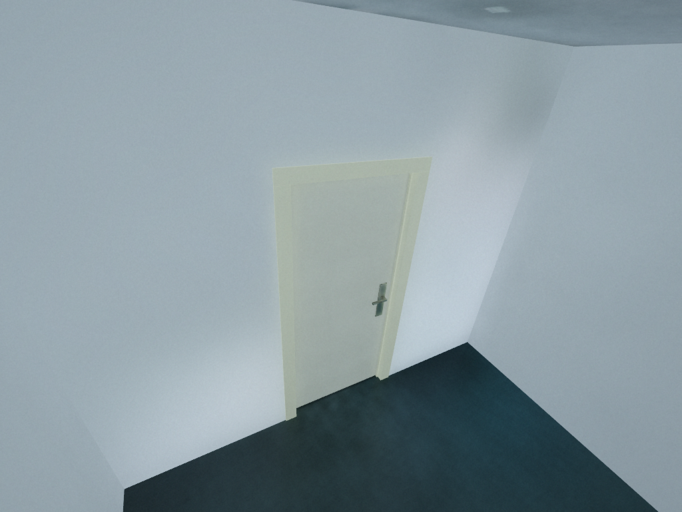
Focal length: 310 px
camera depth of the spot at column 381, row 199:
7 ft.
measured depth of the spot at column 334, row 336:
8 ft.
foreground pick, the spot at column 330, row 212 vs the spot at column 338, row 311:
The spot at column 330, row 212.
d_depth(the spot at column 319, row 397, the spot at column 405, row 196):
2 ft.
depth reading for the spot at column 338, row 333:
8 ft.
